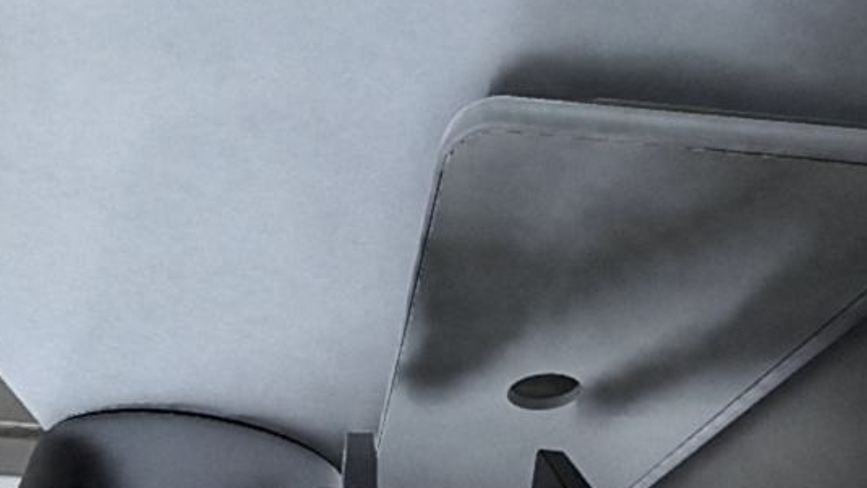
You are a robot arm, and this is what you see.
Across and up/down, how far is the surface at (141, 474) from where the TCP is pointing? I'd say 102 mm left and 31 mm down.
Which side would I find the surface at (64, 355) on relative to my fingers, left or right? It's left for the surface at (64, 355).
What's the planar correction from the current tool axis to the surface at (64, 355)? It's 126 mm left and 14 mm up in the gripper's frame.
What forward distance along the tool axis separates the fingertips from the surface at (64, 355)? The surface at (64, 355): 62 mm.
